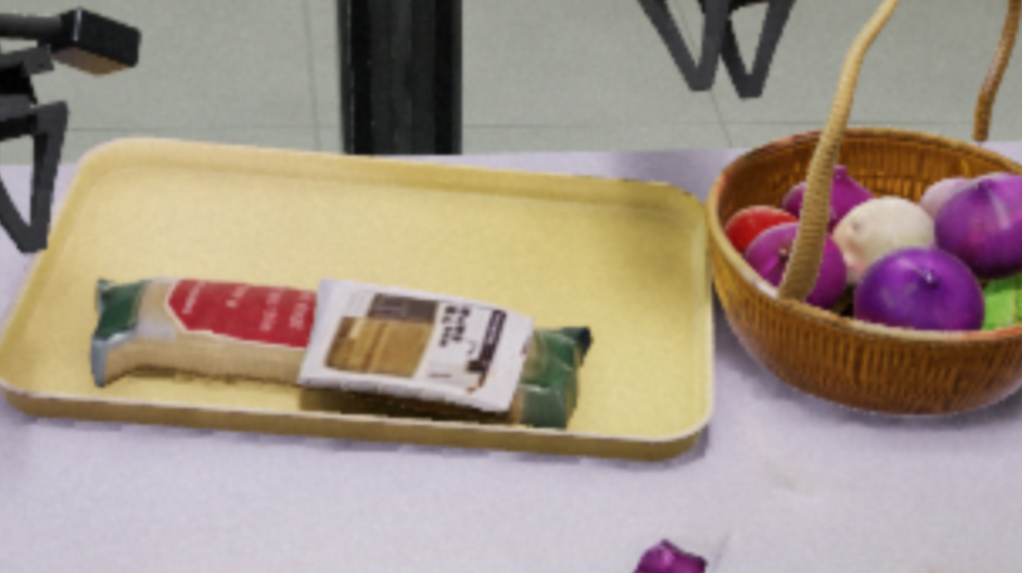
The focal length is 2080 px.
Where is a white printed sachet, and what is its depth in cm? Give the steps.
Location: (355, 325)
Opposite edges: (310, 331), (522, 361)
Size in pixels = √((522 − 310)² + (361 − 331)²) = 214 px
True size ≈ 13.1 cm
Depth = focal length × true size / size in pixels = 2080 × 13.1 / 214 = 127.3 cm
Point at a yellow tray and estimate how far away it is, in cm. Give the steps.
Location: (517, 247)
Opposite edges: (23, 272), (711, 323)
Size in pixels = √((711 − 23)² + (323 − 272)²) = 690 px
True size ≈ 44.9 cm
Depth = focal length × true size / size in pixels = 2080 × 44.9 / 690 = 135.4 cm
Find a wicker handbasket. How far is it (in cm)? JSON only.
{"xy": [935, 372], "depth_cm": 129.3}
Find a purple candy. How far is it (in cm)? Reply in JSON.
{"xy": [656, 571], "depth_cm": 119.4}
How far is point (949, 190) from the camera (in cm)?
140.5
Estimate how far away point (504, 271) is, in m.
1.423
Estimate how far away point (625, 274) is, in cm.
143.5
